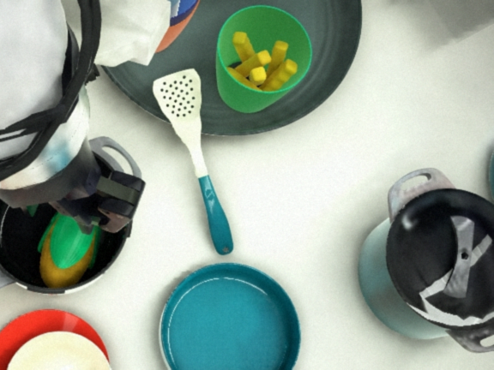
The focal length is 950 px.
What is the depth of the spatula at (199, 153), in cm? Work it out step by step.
Real size ≈ 15.7 cm
Endpoints: (172, 73), (232, 251)
Size in pixels = √((232 − 172)² + (251 − 73)²) = 188 px
Distance from the camera = focal length × real size / size in pixels = 950 × 15.7 / 188 = 79.3 cm
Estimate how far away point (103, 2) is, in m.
0.551
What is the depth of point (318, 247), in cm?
81.0
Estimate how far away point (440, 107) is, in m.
0.861
